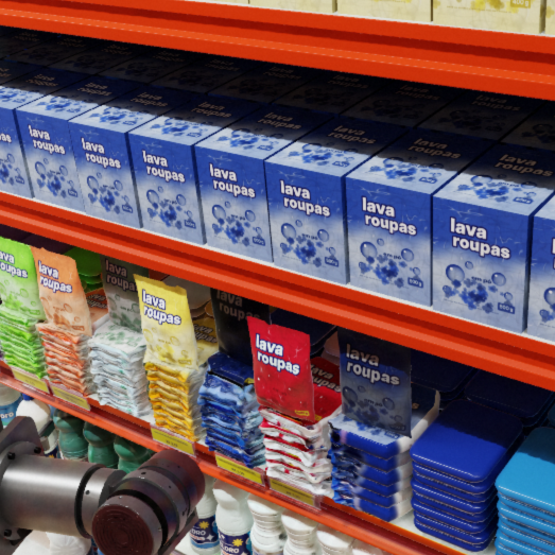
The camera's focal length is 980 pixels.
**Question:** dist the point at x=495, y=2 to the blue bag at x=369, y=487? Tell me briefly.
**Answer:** Roughly 2.6 ft.

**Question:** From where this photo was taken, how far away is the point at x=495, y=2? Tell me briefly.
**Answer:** 3.6 ft from the camera.

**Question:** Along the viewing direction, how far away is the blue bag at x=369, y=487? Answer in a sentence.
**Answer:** The camera is 5.2 ft from the blue bag at x=369, y=487.

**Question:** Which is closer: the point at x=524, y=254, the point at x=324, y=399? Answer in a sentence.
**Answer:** The point at x=524, y=254 is closest.

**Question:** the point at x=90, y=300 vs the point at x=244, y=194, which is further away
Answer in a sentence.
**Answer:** The point at x=90, y=300 is further.

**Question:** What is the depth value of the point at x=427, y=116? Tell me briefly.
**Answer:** Estimated at 4.9 ft.

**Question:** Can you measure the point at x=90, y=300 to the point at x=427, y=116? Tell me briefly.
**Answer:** 2.8 ft or so.

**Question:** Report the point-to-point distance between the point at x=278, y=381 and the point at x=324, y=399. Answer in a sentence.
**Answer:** They're about 0.4 ft apart.

